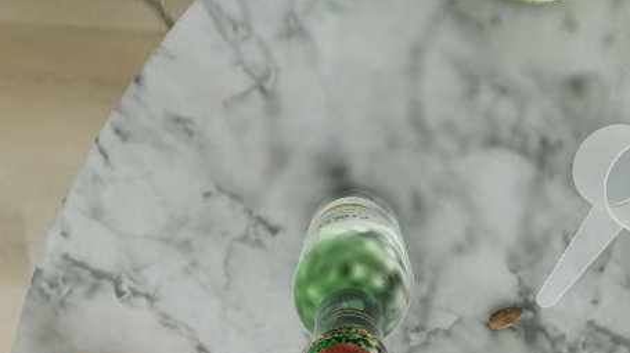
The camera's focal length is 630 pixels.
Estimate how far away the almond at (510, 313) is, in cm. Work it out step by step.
Real size ≈ 2.0 cm
Edges: (490, 324), (521, 308)
Apparent size = sqrt((521 - 490)^2 + (324 - 308)^2) = 35 px
Depth = focal length * real size / apparent size = 630 * 2.0 / 35 = 36.0 cm
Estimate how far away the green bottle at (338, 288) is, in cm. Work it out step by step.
Real size ≈ 4.9 cm
Edges: (292, 284), (412, 296)
Apparent size = sqrt((412 - 292)^2 + (296 - 284)^2) = 121 px
Depth = focal length * real size / apparent size = 630 * 4.9 / 121 = 25.5 cm
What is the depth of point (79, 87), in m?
1.046
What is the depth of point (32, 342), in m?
0.369
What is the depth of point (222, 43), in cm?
31.8
